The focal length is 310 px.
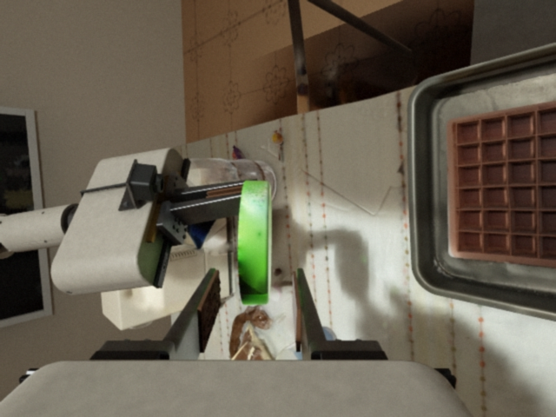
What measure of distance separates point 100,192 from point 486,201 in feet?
1.516

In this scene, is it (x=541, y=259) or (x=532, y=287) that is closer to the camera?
(x=541, y=259)

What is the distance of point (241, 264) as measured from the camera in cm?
21.1

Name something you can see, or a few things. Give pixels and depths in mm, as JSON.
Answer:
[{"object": "brown plastic bag", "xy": [253, 316], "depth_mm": 767}, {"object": "green jar lid", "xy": [257, 294], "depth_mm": 223}]

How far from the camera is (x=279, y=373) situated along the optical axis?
98mm

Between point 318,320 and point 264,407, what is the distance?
0.062 meters

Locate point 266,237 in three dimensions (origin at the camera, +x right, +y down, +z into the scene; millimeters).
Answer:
(-8, 20, 212)

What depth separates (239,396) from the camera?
0.293ft

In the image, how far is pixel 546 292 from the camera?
0.380 m

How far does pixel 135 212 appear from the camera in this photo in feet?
0.926

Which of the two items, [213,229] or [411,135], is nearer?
[411,135]

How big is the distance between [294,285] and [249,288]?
1.96 inches

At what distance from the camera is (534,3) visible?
653 mm

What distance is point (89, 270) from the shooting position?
26.1cm

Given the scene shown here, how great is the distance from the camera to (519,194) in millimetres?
391

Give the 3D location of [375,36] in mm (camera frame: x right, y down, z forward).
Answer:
(319, -563, 1026)

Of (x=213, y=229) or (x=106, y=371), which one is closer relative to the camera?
(x=106, y=371)

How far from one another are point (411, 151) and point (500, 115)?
0.107m
